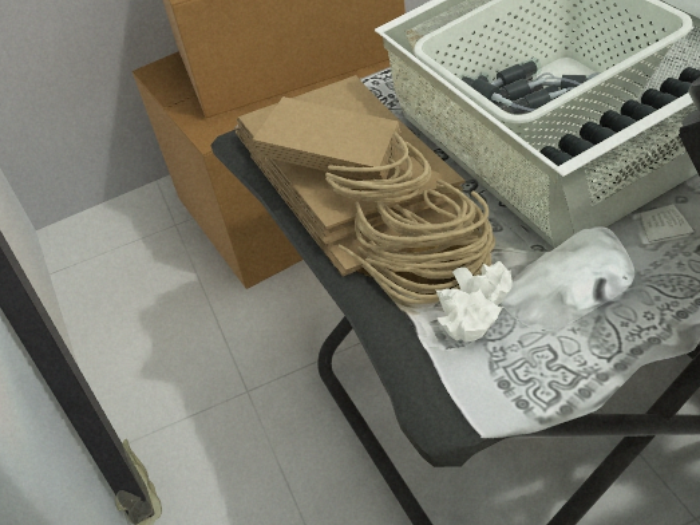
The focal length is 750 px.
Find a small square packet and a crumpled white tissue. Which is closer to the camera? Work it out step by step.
Small square packet: pixel (660, 224), depth ≈ 65.1 cm
Crumpled white tissue: pixel (471, 324), depth ≈ 57.4 cm
Compare the depths: 57.4 < 65.1
Closer: crumpled white tissue
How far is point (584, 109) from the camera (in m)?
0.71
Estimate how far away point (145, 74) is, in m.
1.23
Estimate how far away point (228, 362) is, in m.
1.13
